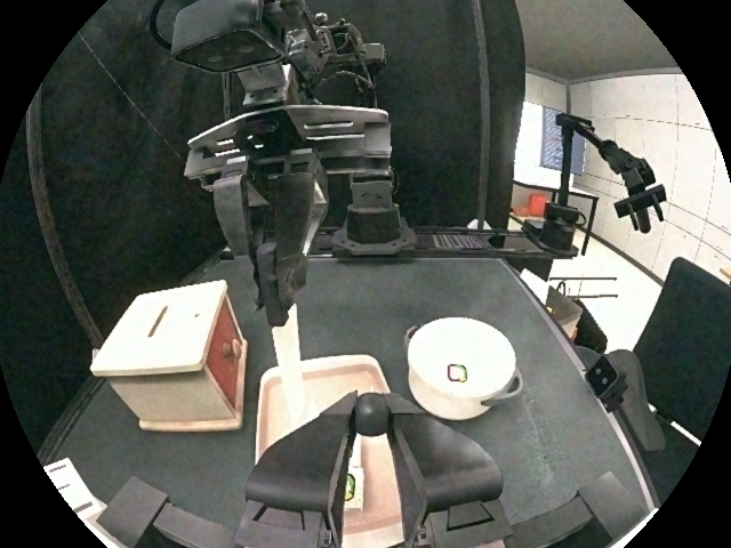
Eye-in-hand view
How far does the TCP still need to travel forward to reach the level of the wooden box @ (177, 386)?
5.4 centimetres

Up or down, going by the wrist camera, to point the end effector at the wooden box?
down

Does reaching the wooden box mean moving the hand left or right?
left

